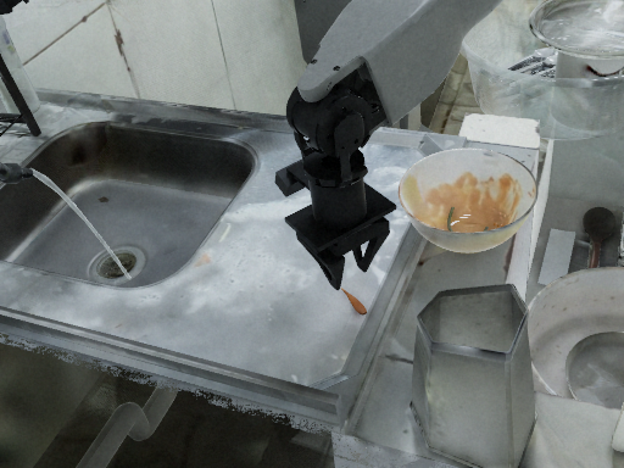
In this image, is the surface at (87, 139) over 300 centimetres away from the camera?
1: No
2: Yes
-> 1
the depth at the white bowl near (506, 179)?
1: 26.1 centimetres
2: 48.9 centimetres
3: 13.9 centimetres
4: 91.8 centimetres
-> 4
Find the real distance, not the image one, between the steel sink basin near (82, 157) and the surface at (87, 139).
1: 8.4 centimetres
2: 3.9 centimetres
3: 18.3 centimetres
4: 39.8 centimetres
-> 2
Could you work out the distance between the white bowl near (506, 179) and the wire dish rack near (6, 78)?
1: 35.7 centimetres
2: 83.7 centimetres
3: 54.7 centimetres
-> 2
Which is closer to where the photo was taken from, the dark spoon near (596, 227) or the wire dish rack near (6, 78)?
1: the dark spoon
2: the wire dish rack
-> 2
